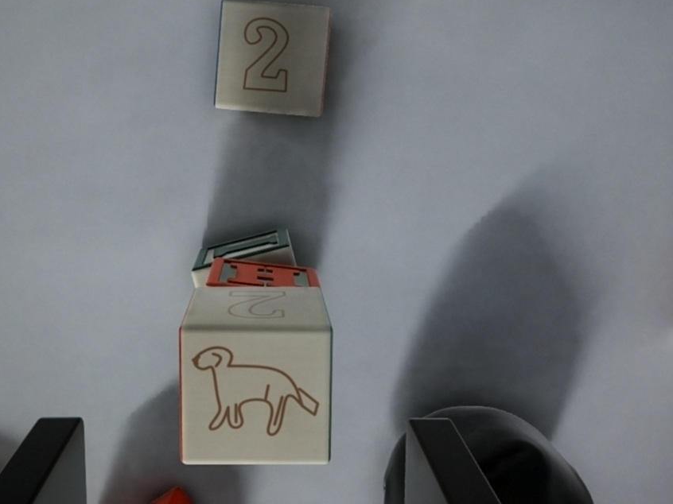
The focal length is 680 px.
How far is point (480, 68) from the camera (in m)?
0.218
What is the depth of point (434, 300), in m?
0.228
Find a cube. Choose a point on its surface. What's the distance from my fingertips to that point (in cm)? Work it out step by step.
Where the fingertips would meet: pixel (246, 463), depth ≈ 11.8 cm
Cube: pixel (274, 77), depth ≈ 18.8 cm
Ahead = object depth - fingertip depth = 18.8 - 11.8 = 7.0 cm
Right of the fingertips ≈ 0.6 cm
Down from the fingertips ≈ -8.0 cm
Straight-line distance = √(ahead² + right² + down²) = √(7.0² + 0.6² + (-8.0)²) = 10.6 cm
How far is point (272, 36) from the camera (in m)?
0.186
